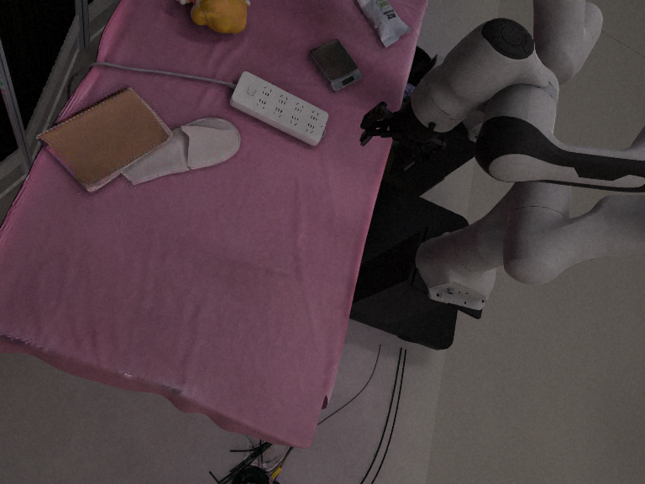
Report the depth value at the digital kitchen scale at column 335, row 58.
The digital kitchen scale at column 335, row 58 is at a depth of 134.8 cm.

How far is the white snack bag at column 383, row 22 to the brown notebook at column 102, row 155?
distance from the white snack bag at column 383, row 22 to the brown notebook at column 102, row 155 is roughly 84.5 cm

Estimate the distance between the camera and the white slipper at column 184, row 154.
From the viewpoint of this photo, the white slipper at column 184, row 154 is 112.9 cm away.

What is the distance between the camera and the white snack bag at column 383, row 22?
The camera depth at the white snack bag at column 383, row 22 is 143.8 cm.

